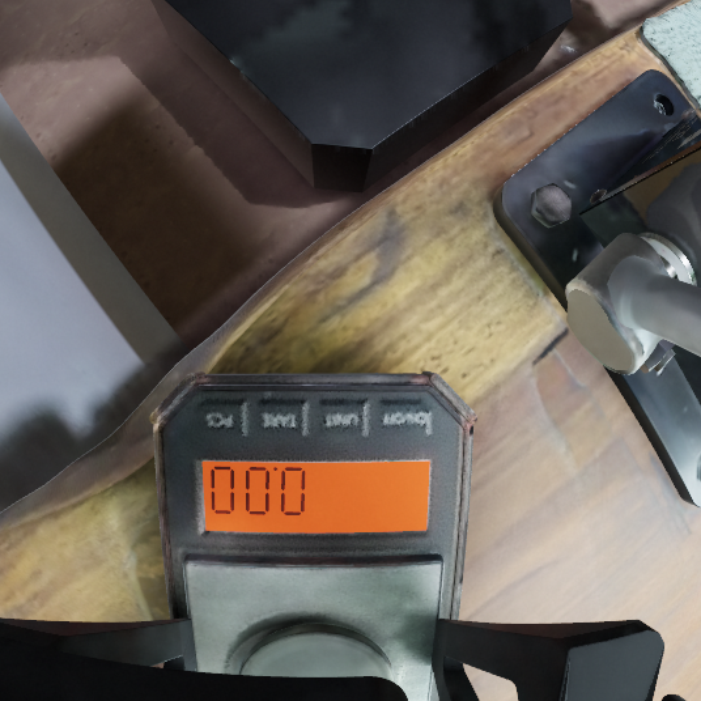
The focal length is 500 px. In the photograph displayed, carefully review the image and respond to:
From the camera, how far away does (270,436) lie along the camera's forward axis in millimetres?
125

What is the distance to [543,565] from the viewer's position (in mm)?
164

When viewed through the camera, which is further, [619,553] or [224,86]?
[224,86]

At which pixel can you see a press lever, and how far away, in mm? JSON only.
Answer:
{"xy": [634, 332], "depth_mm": 119}

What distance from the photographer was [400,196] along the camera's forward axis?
0.16 metres

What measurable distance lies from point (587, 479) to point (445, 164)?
12.3 centimetres

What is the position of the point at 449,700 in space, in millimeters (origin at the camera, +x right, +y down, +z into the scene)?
(27, 89, 105)

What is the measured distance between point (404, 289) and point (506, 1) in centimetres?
82.6

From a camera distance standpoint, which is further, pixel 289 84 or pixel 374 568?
pixel 289 84

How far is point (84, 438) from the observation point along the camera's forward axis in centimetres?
36.1

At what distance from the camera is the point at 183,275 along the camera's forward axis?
2.948 ft

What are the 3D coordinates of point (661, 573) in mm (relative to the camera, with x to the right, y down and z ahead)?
(132, 91, 167)

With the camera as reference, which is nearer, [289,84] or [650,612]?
[650,612]

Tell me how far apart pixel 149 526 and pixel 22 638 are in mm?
109

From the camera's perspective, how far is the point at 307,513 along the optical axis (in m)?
0.13

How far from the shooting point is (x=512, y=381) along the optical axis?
16.4 cm

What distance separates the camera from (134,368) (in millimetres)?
576

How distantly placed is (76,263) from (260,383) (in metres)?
0.65
